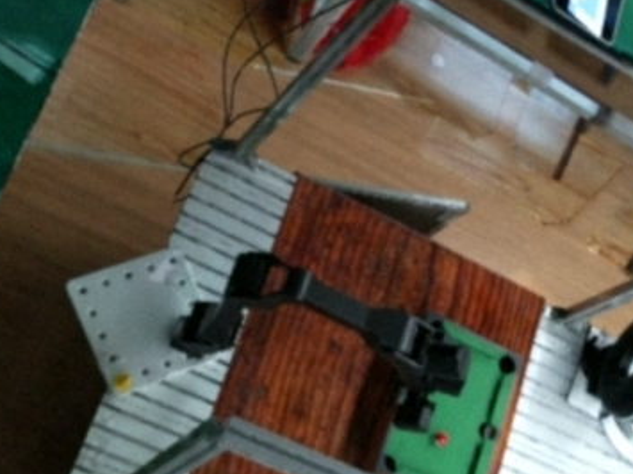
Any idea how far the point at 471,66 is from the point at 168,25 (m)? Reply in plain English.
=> 0.91 metres or so.
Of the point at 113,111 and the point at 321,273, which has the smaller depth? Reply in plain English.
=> The point at 321,273, it seems.
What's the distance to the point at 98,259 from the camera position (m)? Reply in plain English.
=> Estimated at 3.06 metres.
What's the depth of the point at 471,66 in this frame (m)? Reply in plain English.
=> Close to 3.66 metres.
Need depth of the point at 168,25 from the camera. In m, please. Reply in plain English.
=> Somewhere near 3.33 metres.
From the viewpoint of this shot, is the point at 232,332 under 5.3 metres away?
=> yes
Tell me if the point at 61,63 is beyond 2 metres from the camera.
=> yes
